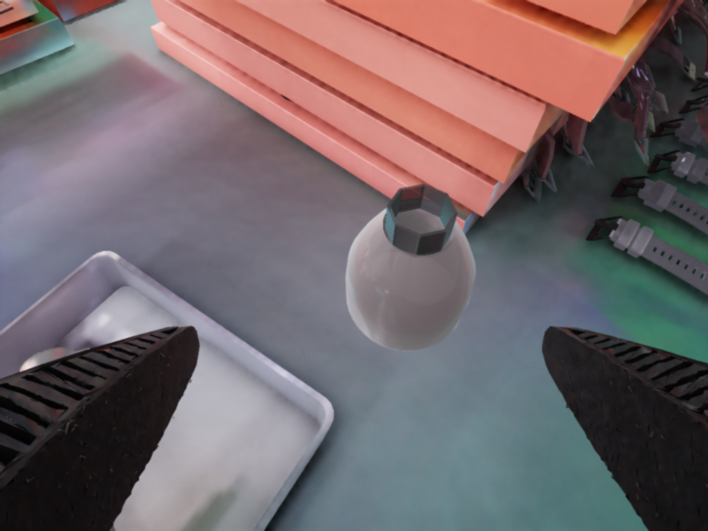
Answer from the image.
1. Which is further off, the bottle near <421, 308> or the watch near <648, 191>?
The watch is the more distant one.
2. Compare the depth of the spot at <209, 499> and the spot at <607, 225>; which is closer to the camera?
Going with the spot at <209, 499>.
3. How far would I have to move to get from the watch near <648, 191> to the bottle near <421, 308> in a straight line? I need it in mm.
About 199 mm, straight-line.
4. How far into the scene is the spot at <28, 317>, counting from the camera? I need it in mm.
202 mm or so.
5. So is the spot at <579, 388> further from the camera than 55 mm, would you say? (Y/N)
Y
